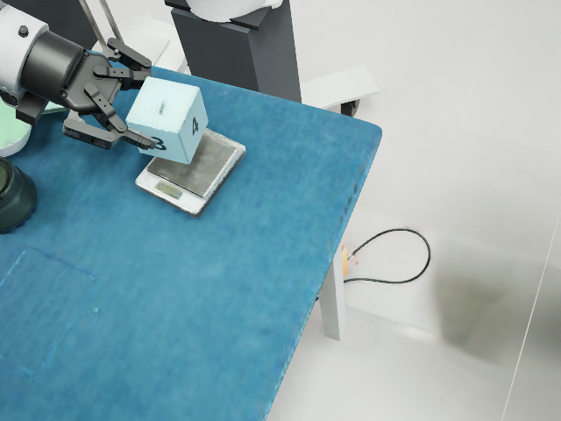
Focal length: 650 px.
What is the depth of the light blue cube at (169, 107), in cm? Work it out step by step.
Real size ≈ 9.6 cm
Endpoints: (157, 156), (176, 82)
Size in pixels = √((176 − 157)² + (156 − 82)²) = 76 px
Depth = focal length × real size / size in pixels = 650 × 9.6 / 76 = 82.1 cm
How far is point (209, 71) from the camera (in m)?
1.14
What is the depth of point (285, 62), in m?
1.19
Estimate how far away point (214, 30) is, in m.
1.03
